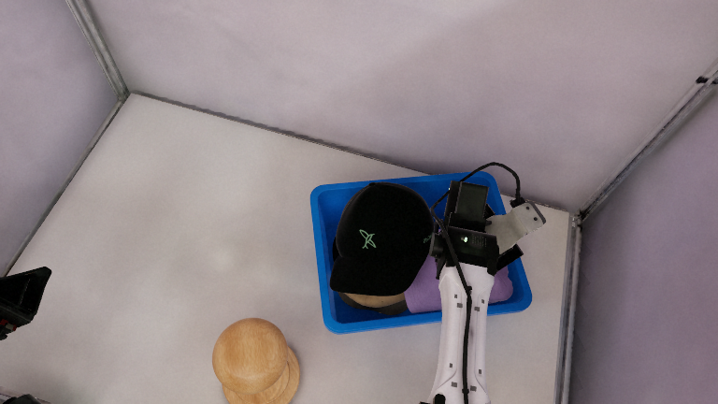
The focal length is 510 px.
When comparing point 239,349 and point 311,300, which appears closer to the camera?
point 239,349

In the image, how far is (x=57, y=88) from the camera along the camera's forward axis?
111.4cm

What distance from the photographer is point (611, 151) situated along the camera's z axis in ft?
3.448

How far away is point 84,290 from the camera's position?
1037 mm

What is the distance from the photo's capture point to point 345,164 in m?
1.230

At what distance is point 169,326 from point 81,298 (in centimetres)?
19.2

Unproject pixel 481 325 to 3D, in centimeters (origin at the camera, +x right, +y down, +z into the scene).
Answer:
(14.4, 14.6, 59.8)

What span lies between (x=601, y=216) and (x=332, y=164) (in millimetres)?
632

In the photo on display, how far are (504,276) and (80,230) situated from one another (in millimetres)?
890

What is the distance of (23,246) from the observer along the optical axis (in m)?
1.132

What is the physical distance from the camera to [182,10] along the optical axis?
1.040 metres

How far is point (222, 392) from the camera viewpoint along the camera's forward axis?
958 millimetres

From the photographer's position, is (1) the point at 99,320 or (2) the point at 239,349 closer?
(2) the point at 239,349

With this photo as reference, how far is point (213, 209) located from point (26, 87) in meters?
0.442

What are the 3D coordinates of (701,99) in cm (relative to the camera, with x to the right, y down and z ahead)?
(58.5, -17.5, 86.9)

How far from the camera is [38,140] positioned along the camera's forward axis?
1104 millimetres

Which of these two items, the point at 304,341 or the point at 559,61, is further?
the point at 304,341
